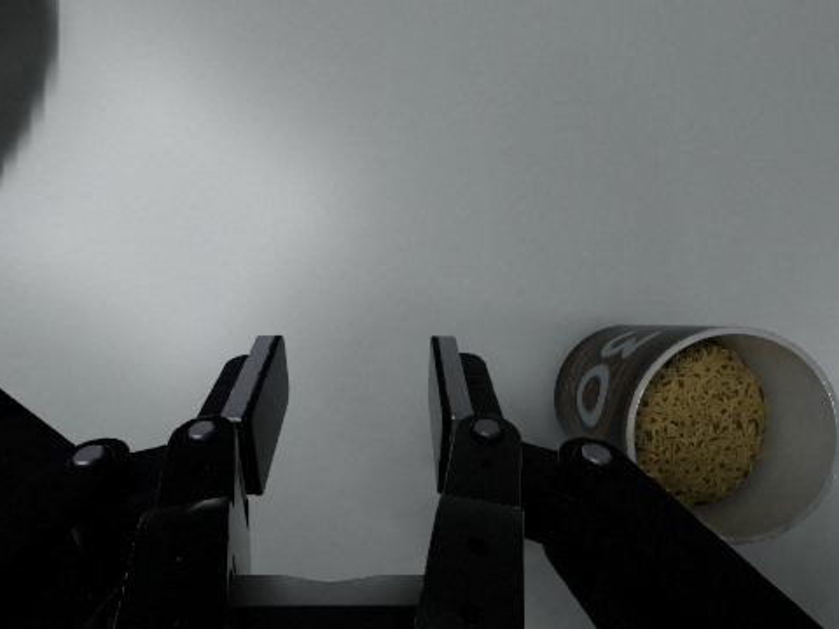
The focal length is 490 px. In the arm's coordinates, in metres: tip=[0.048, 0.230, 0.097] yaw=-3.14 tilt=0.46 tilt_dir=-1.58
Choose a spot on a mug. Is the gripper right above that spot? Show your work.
Mug: pixel (600, 393)
Where the gripper would land: (371, 337)
Gap right in the image ≈ 0.109 m
Gap up in the image ≈ -0.023 m
Image right, in the arm's axes = (cos(yaw), sin(yaw)) = (cos(-3.14), sin(-3.14)) = (-1.000, -0.002)
Image up, in the arm's axes = (-sin(yaw), cos(yaw)) = (0.002, -1.000)
Move = gap right × image right + gap up × image up = 0.109 × (-1.000, -0.002) + (-0.023) × (0.002, -1.000) = (-0.109, 0.023) m
Goal = tip + move = (0.048, 0.230) + (-0.109, 0.023) = (-0.061, 0.253) m
Distance to move = √((-0.109)² + 0.023²) = 0.111 m
Lined up (within 0.02 m)? 0.111 ≥ 0.02, so no
